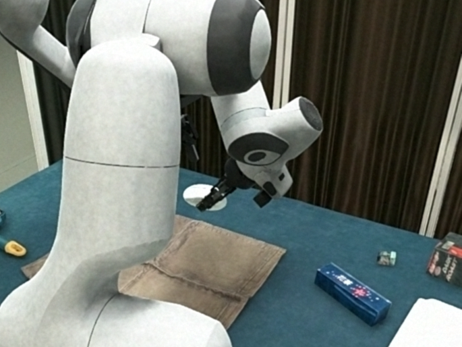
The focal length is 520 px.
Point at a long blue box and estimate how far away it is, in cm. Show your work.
Location: (371, 310)
Endpoints: (317, 271), (385, 317)
Size in the image = √((385 − 317)² + (317 − 271)²) = 82 px
Physical size ≈ 16.8 cm
Depth = focal length × physical size ÷ size in the image = 520 × 16.8 ÷ 82 = 106.5 cm
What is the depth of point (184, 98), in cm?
104.6
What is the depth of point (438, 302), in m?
1.082
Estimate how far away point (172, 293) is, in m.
1.133
